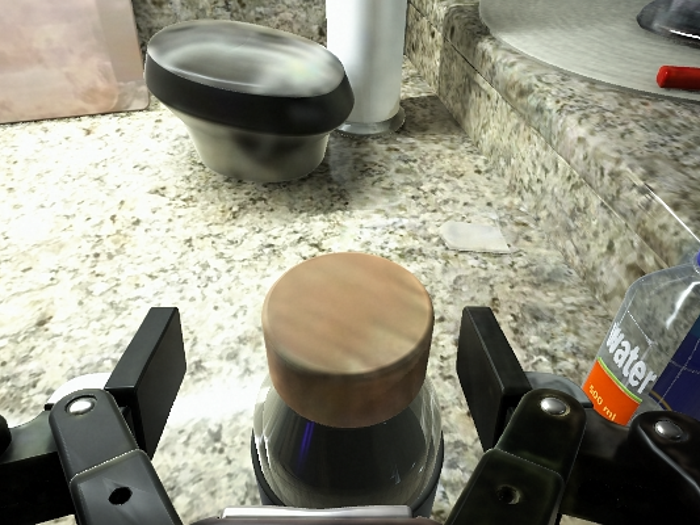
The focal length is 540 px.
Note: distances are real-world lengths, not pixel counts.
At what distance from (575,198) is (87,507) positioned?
0.47m

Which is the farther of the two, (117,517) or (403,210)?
(403,210)

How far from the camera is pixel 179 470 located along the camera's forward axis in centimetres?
35.1

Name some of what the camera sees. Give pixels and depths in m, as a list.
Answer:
- red bar (680, 75): 0.481 m

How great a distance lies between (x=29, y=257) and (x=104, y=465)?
1.639ft

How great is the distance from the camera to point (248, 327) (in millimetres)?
442

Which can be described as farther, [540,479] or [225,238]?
[225,238]

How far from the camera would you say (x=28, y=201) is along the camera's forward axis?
0.57 m

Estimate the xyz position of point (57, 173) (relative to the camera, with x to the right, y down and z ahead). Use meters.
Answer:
(-0.337, -0.102, 0.611)

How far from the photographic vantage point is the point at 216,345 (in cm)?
42.8

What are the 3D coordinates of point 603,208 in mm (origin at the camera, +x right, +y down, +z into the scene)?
(202, -44, 443)

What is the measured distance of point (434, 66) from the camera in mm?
752

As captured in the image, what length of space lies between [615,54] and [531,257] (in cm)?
22.9

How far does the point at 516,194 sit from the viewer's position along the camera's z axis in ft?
1.90

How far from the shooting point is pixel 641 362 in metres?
0.29

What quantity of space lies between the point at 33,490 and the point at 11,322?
410 mm

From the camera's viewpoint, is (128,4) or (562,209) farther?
(128,4)

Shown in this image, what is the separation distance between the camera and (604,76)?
20.17 inches
